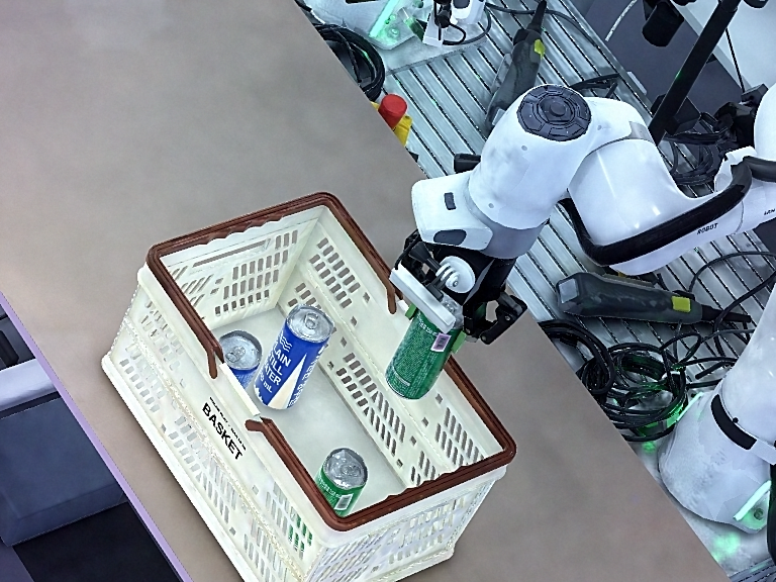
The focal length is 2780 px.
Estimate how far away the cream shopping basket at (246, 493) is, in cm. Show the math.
Real span ≈ 44.9 cm
Edges: (193, 231), (419, 570)
Apparent span = sqrt((419 - 193)^2 + (570 - 231)^2) = 407 px
Distance = focal length * real span / apparent span = 2780 * 44.9 / 407 = 306.7 cm
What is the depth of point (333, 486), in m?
2.925
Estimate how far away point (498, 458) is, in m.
2.928
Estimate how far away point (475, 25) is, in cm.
380.3
